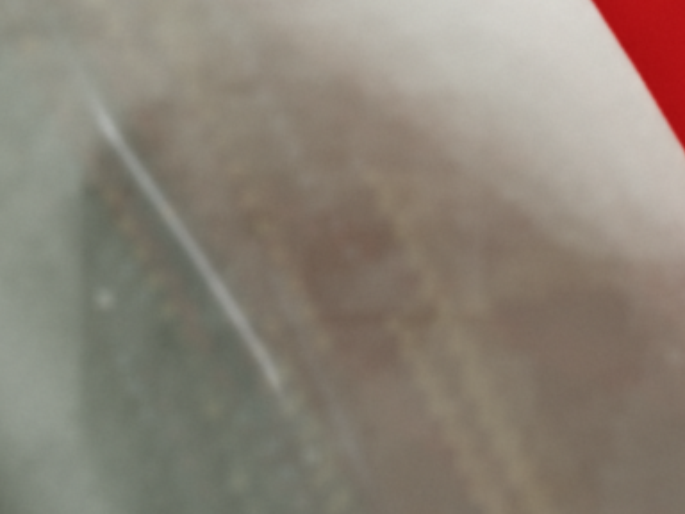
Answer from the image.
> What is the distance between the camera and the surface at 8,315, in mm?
approx. 52 mm
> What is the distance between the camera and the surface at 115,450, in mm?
approx. 49 mm
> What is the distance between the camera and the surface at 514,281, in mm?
approx. 51 mm
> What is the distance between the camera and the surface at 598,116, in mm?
approx. 53 mm
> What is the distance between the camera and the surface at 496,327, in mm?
approx. 50 mm
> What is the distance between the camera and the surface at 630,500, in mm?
approx. 50 mm
